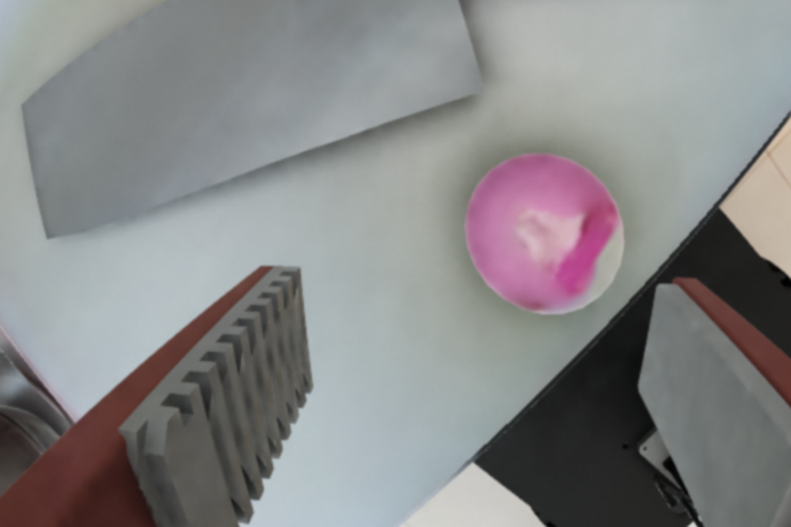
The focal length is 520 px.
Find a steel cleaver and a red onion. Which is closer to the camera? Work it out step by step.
Steel cleaver: pixel (258, 54), depth ≈ 16.3 cm
Red onion: pixel (556, 210), depth ≈ 13.8 cm
Depths: 13.8 < 16.3
Closer to the camera: red onion
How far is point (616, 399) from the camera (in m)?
0.777
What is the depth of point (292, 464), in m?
0.201
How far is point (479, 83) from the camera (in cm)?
16.2
